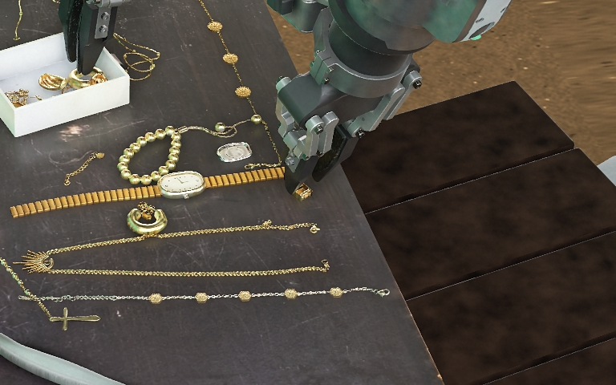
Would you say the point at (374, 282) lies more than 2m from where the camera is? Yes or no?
no

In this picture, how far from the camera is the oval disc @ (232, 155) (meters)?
1.36m

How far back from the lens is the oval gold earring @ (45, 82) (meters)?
1.41m

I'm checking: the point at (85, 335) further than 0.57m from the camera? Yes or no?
yes

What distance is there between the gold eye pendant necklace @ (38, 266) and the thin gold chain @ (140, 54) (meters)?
0.22m

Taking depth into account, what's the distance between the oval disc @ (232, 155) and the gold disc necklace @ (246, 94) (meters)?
0.07m

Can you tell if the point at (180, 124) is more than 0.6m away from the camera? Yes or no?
yes

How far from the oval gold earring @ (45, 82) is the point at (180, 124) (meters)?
0.10m

